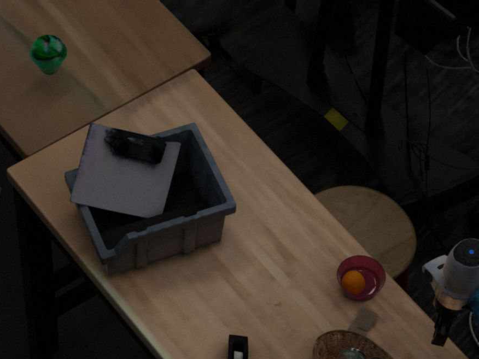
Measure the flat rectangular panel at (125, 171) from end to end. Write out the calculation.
Physical size ≈ 20.1 cm
Opposite edges: (116, 212), (134, 132)
Size in the image = √((134 − 116)² + (212 − 132)²) = 82 px
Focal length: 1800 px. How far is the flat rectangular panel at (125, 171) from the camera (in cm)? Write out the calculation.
Depth = focal length × physical size ÷ size in the image = 1800 × 20.1 ÷ 82 = 441.2 cm
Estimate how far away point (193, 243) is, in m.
4.411
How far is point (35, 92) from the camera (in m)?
4.739
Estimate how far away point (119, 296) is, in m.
4.367
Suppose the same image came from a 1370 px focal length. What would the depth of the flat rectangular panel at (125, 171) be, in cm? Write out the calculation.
Depth = focal length × physical size ÷ size in the image = 1370 × 20.1 ÷ 82 = 335.8 cm
